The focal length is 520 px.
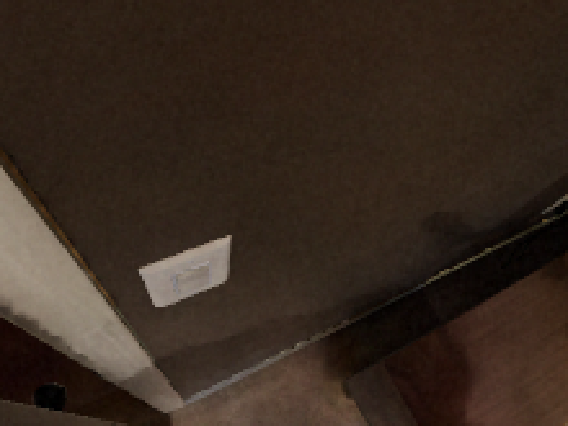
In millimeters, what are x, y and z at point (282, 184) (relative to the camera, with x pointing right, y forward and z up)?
(3, 414, 18)

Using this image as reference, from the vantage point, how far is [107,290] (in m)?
0.454

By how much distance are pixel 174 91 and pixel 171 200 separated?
0.349 ft

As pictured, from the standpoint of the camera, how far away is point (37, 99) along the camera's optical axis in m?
0.239

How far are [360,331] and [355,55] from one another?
1462 mm

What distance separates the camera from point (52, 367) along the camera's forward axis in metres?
1.538

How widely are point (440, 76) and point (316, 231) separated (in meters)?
0.239

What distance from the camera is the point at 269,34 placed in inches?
10.16

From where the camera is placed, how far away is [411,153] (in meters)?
0.476

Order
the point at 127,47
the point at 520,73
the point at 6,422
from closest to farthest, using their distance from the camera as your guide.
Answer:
the point at 127,47 < the point at 6,422 < the point at 520,73

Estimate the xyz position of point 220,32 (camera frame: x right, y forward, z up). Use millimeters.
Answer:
(-21, 245, 70)

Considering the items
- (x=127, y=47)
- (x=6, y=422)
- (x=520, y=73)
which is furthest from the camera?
(x=520, y=73)

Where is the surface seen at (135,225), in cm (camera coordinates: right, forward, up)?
(-8.9, 37.2, -1.3)

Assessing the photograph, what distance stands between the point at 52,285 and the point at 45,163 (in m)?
0.125

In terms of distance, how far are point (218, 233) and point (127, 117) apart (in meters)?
0.187

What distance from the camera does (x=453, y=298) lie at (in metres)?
1.754

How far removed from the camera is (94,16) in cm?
21.5

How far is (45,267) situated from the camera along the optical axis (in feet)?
1.124

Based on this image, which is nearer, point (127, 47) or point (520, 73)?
point (127, 47)

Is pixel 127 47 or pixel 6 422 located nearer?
pixel 127 47

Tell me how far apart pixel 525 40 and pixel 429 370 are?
38.59 inches

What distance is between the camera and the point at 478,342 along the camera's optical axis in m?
1.235
